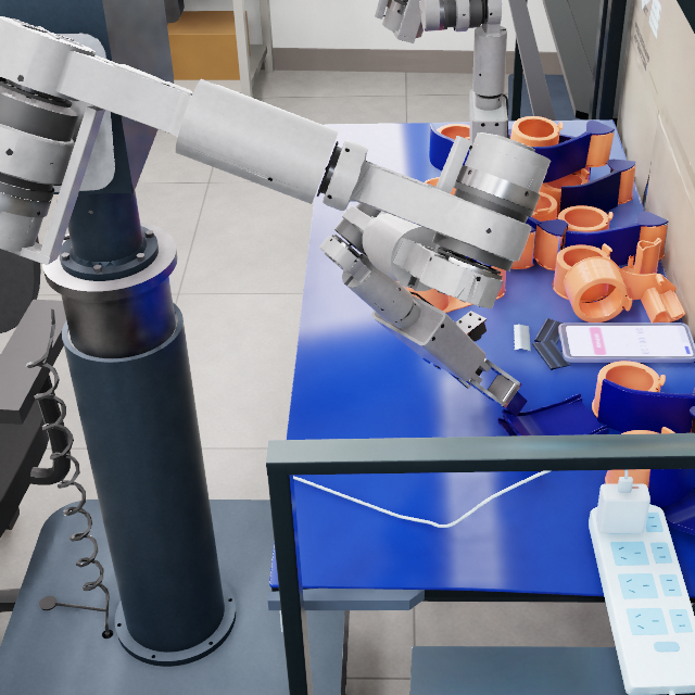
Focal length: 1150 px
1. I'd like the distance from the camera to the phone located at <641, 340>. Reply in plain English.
The phone located at <641, 340> is at a depth of 1.52 metres.
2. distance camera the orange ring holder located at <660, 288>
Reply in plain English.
The orange ring holder located at <660, 288> has a depth from the camera of 1.59 metres.
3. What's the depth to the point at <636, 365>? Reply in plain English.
The z-distance from the camera to the point at <636, 365> is 1.41 metres.
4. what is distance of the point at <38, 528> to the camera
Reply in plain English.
The distance between the lens and the point at <38, 528> is 2.32 metres.
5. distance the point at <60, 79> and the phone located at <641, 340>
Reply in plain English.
Taking depth into account, the point at <60, 79> and the phone located at <641, 340> are 0.92 metres apart.
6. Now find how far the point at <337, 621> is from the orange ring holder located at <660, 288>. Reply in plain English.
The real-world distance between the orange ring holder located at <660, 288> and the point at <337, 621> is approximately 0.71 metres.
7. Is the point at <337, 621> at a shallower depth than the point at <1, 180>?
No
